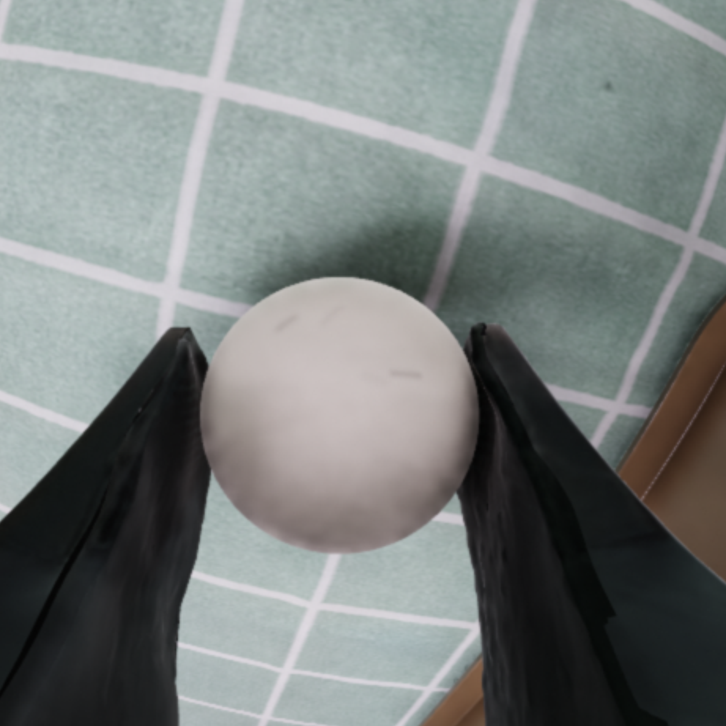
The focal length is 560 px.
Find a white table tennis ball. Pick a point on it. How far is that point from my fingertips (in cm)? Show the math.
Where the fingertips would meet: at (340, 365), depth ≈ 8.7 cm
White table tennis ball: at (314, 418), depth ≈ 6.1 cm
Forward = object depth - fingertip depth = 6.1 - 8.7 = -2.6 cm
Right of the fingertips ≈ -0.2 cm
Down from the fingertips ≈ 0.3 cm
Distance = sqrt(forward^2 + right^2 + down^2) = sqrt((-2.6)^2 + (-0.2)^2 + 0.3^2) = 2.6 cm
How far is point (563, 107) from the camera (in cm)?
9.0
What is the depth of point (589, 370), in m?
0.109
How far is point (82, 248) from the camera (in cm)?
10.0
